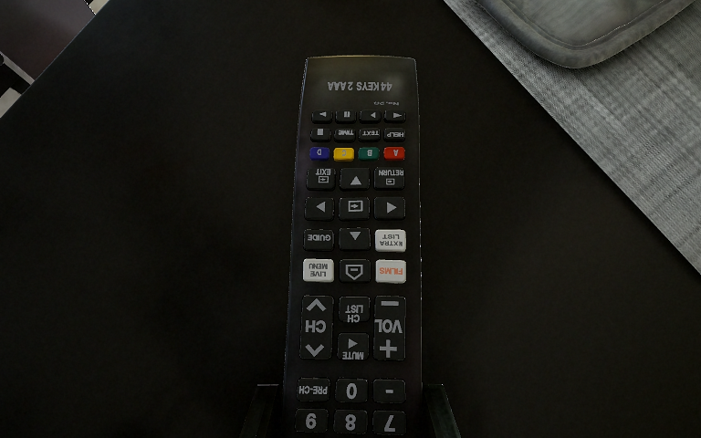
Could you estimate how far the black remote seen at x=370, y=325 is from the camera?
141 mm
Which one is deeper in the image, the spot at pixel x=287, y=424 or the spot at pixel x=474, y=229?
the spot at pixel x=474, y=229
Need depth of the spot at pixel x=510, y=89 from the camera.
227 mm
I want to know how far the spot at pixel x=287, y=424 is from the black remote seen at x=370, y=325.
38 mm
